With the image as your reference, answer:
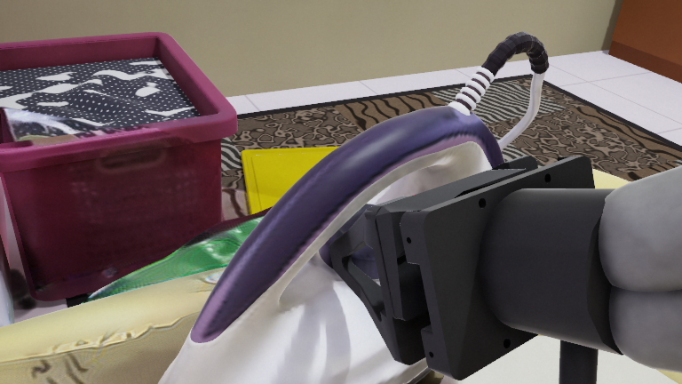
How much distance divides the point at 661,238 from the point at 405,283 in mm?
93

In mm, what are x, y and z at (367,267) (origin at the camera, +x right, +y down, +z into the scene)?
(14, 39, 313)

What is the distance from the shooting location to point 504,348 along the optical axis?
23.4 centimetres

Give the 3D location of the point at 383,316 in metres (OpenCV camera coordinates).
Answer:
(0.018, 0.052, 0.249)

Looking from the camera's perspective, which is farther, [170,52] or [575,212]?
[170,52]

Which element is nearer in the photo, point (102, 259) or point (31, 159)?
point (31, 159)

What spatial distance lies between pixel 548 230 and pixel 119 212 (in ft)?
3.060

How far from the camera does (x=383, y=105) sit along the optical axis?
6.387ft

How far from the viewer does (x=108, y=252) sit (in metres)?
1.053

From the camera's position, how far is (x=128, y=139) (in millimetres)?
926

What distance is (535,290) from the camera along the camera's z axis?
0.205 meters

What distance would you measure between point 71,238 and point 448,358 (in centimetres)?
92.9

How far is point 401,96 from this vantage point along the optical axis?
202.5 centimetres

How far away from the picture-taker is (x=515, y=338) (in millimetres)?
237

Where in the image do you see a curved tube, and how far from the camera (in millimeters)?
(519, 44), 347 millimeters

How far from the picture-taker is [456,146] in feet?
1.085

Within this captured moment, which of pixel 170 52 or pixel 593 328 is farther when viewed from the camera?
pixel 170 52

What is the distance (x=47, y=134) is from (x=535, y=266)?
98.3 cm
